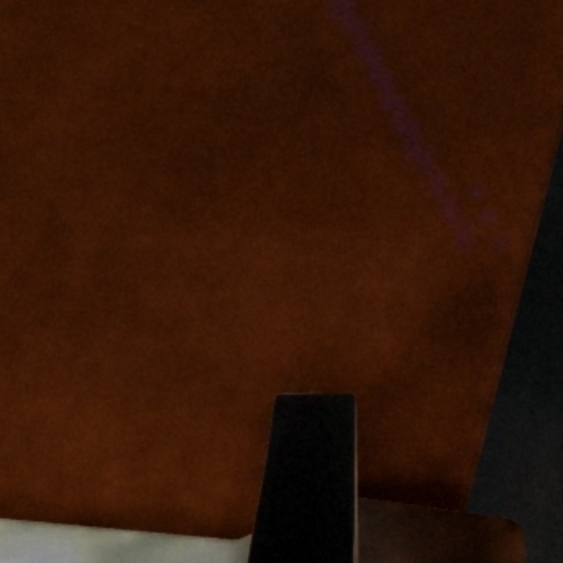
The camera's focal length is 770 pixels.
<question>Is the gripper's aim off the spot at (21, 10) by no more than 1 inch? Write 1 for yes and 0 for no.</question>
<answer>0</answer>
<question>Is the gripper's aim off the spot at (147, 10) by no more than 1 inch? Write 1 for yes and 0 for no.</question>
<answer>0</answer>
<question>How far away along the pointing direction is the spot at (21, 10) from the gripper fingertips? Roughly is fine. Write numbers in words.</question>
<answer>three inches</answer>
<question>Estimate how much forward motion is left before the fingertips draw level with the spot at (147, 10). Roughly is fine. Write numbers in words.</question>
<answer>three inches</answer>
